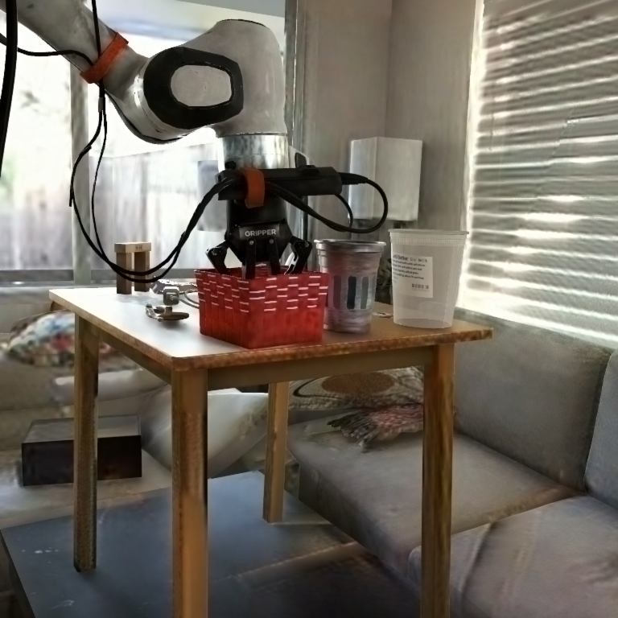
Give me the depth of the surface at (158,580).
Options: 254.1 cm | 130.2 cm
130.2 cm
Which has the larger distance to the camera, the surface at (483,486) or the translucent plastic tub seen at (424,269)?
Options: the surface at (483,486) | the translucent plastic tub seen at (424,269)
the surface at (483,486)
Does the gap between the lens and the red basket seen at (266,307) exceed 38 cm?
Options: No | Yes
Yes
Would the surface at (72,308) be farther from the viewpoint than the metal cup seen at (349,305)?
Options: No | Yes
Yes
